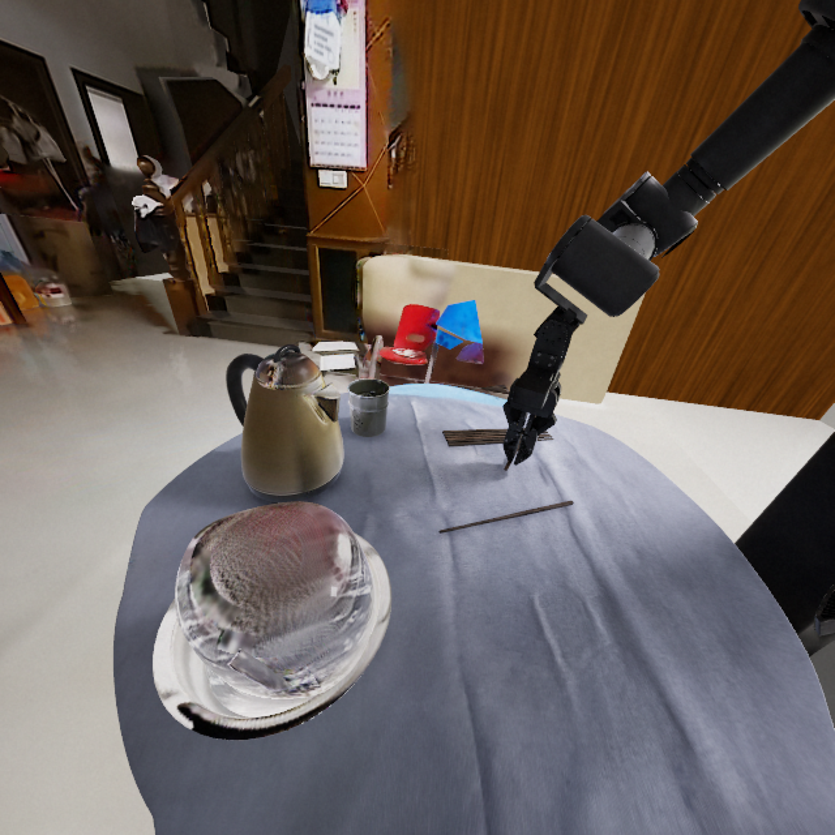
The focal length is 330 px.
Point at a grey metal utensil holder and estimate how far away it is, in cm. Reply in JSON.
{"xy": [373, 407], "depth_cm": 65.0}
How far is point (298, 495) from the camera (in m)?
0.507
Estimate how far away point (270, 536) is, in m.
0.279
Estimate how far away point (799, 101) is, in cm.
43.0
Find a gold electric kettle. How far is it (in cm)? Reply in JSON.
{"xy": [288, 463], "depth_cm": 47.7}
